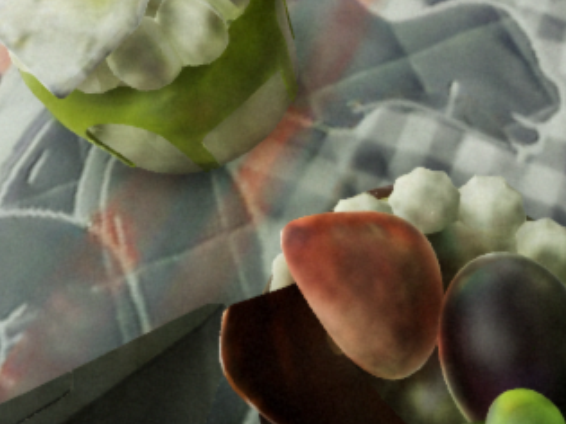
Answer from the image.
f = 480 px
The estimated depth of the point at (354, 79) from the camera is 14.3 centimeters.
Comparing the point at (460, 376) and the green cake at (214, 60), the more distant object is the green cake at (214, 60).
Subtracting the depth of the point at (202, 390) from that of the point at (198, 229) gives 4.2 centimeters.
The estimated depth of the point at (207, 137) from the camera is 12.6 centimeters.
